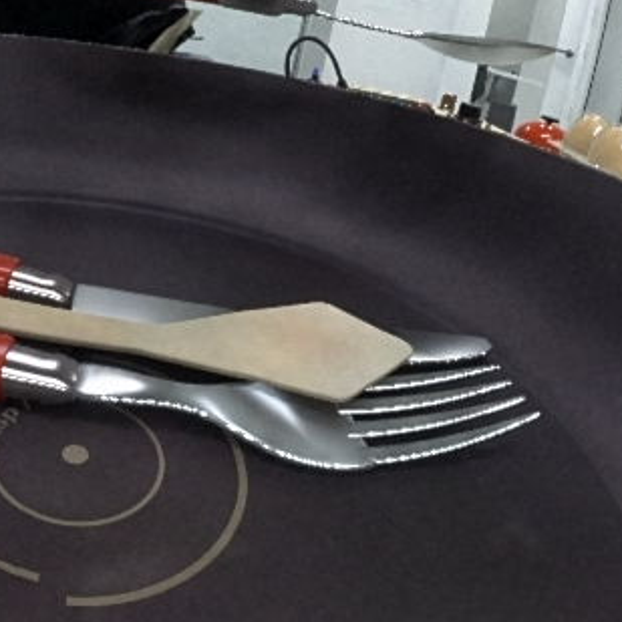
Prompt: Looking at this photo, would you say the wooden utensil @ x=290, y=345 is nearer to the camera than the spot at x=592, y=266? True or false?
Response: true

Prompt: Looking at this photo, would you say the spot at x=264, y=379 is nearer to the camera than the spot at x=308, y=560? True or false?
Response: false

Prompt: Looking at this photo, would you say the fork @ x=317, y=427 is nearer to the camera than the spot at x=282, y=224? True or false?
Response: true

Prompt: Looking at this photo, would you say the spot at x=101, y=87 is nearer to the camera than the spot at x=21, y=399? True or false?
Response: false

Prompt: I want to know how far the spot at x=248, y=246 is from the camera. Answer in a sentence.
Response: The distance from the camera to the spot at x=248, y=246 comes out to 19.1 cm.

Prompt: how far away is the fork @ x=317, y=427 from the wooden utensil @ x=290, y=345
Answer in a sentence.
Response: The estimated distance from the fork @ x=317, y=427 to the wooden utensil @ x=290, y=345 is 2.2 cm.

